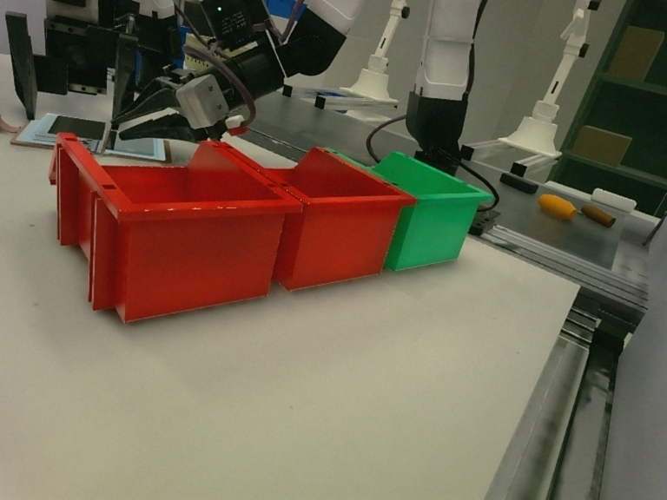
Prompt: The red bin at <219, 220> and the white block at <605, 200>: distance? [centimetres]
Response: 91.5

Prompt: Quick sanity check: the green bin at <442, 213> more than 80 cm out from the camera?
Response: No

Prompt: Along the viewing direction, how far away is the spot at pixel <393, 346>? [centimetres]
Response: 33.1

